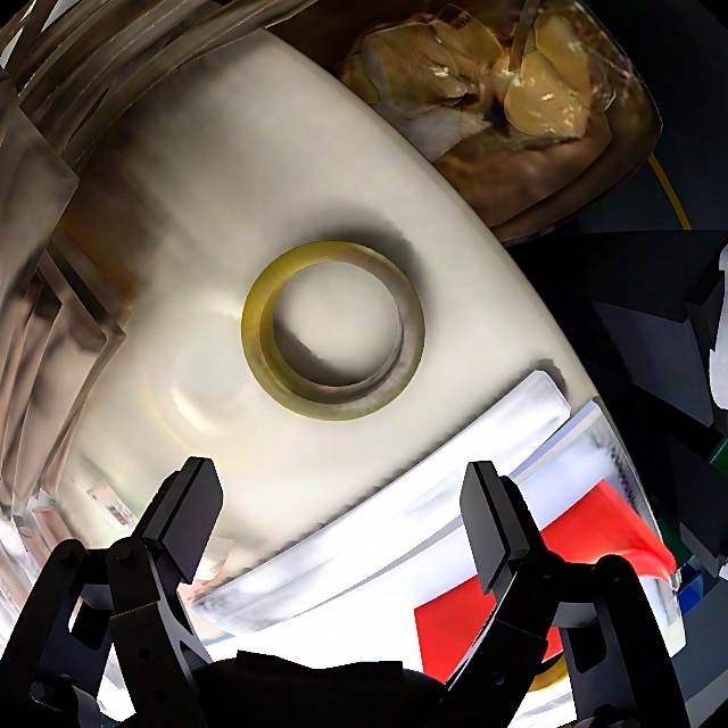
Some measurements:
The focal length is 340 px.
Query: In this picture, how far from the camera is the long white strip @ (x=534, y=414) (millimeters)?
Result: The long white strip @ (x=534, y=414) sits about 181 mm away.
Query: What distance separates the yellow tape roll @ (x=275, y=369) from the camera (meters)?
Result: I'd say 0.172 m.
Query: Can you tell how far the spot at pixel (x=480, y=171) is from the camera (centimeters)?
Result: Roughly 44.0 cm from the viewpoint.
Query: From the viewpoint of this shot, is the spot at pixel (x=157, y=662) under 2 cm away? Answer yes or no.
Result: No.
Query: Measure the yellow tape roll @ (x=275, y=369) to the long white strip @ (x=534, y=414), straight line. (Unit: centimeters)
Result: I'd say 14.8 cm.
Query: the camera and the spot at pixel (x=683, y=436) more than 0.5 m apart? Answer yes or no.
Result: Yes.
